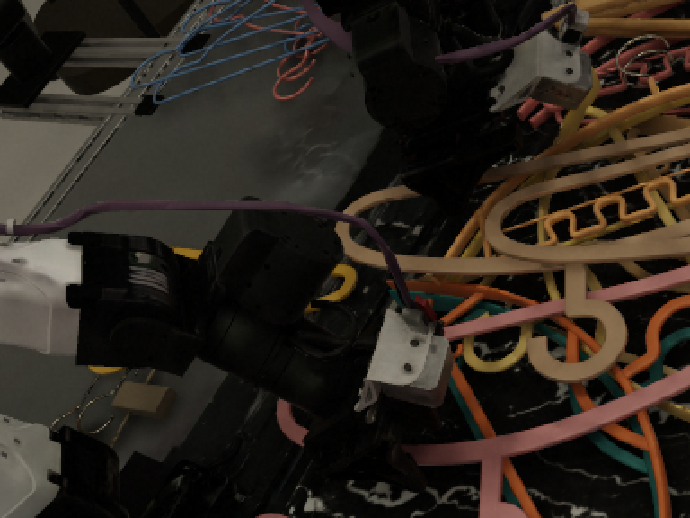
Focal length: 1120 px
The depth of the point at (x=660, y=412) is 801 millimeters.
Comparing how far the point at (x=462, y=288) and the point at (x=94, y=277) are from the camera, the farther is the point at (x=462, y=288).
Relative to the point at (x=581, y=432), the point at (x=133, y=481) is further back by 220 millimeters.
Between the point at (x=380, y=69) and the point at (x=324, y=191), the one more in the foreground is the point at (x=380, y=69).
